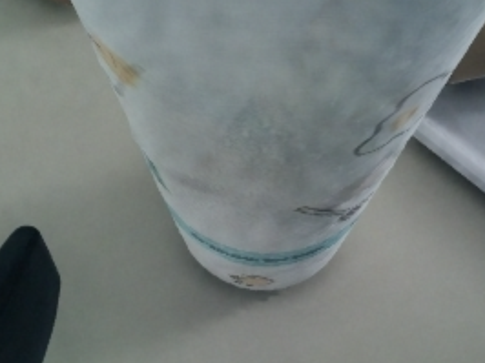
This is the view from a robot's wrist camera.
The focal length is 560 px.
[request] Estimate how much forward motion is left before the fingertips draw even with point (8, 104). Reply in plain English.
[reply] The forward distance from the fingertips along the gripper's axis to point (8, 104) is 14.8 centimeters.
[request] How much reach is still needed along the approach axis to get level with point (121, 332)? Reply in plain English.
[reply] In the pointing direction, the distance still to close between the jaws and point (121, 332) is 4.7 centimeters.
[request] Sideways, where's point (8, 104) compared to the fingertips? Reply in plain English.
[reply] Centering the tool tip on point (8, 104) calls for a sideways translation of 13.5 centimeters to the left.
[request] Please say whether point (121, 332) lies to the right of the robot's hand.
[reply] no
